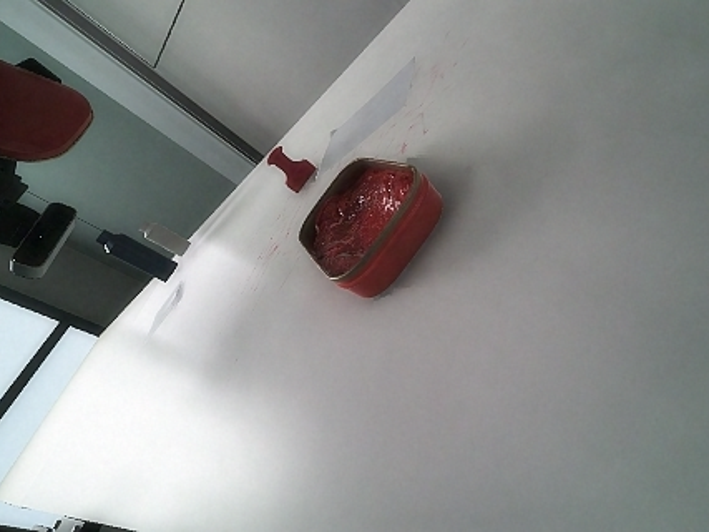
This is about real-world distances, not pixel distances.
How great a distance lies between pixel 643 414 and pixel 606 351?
0.019 m

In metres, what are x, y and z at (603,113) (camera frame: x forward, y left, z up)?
(0.155, -0.108, 0.066)

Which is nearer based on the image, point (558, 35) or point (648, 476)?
point (648, 476)

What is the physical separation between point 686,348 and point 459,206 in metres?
0.126

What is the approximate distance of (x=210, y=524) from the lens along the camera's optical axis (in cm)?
22.4

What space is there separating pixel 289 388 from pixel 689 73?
0.245 m

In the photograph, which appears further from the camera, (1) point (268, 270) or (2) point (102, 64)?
(2) point (102, 64)

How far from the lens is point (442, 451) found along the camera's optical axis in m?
0.130

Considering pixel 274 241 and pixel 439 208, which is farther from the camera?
pixel 274 241

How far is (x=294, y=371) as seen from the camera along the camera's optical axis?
0.244 meters

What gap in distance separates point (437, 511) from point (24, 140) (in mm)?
321

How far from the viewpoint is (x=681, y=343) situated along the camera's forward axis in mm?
92

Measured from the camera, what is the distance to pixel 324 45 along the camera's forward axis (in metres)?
1.154

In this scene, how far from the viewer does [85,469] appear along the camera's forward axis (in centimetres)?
55.9

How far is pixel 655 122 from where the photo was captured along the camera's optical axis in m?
0.133

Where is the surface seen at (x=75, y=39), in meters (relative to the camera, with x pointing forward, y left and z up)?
(1.367, 0.952, 0.779)

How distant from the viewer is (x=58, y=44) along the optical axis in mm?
1402

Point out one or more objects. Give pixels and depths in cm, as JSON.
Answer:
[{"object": "red tin", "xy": [374, 198], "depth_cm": 28.0}, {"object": "paper", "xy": [364, 130], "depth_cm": 41.4}, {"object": "red stamp", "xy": [299, 170], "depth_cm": 48.0}]
